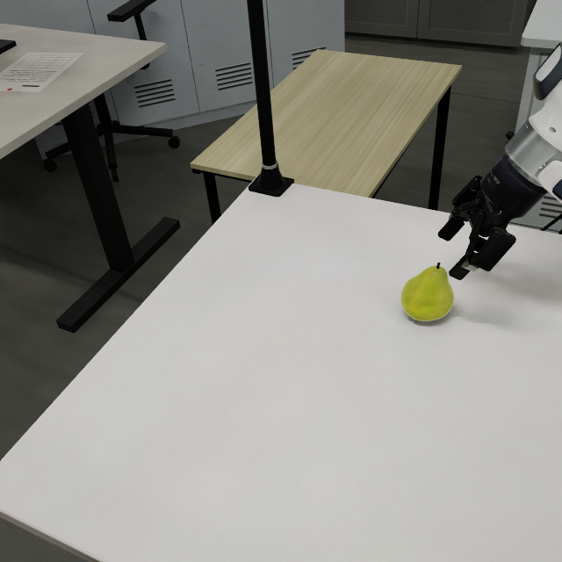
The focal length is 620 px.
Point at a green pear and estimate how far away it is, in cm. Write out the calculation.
Position in the image: (429, 298)
Edge pixels: (403, 308), (450, 285)
Size in the image = sqrt((450 - 403)^2 + (308 - 285)^2) = 52 px
Physical size: about 7.8 cm
Depth = focal length * physical size / size in the image = 620 * 7.8 / 52 = 93.0 cm
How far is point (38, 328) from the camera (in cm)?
211.8
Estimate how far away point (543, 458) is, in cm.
76.2
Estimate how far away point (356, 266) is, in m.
1.06
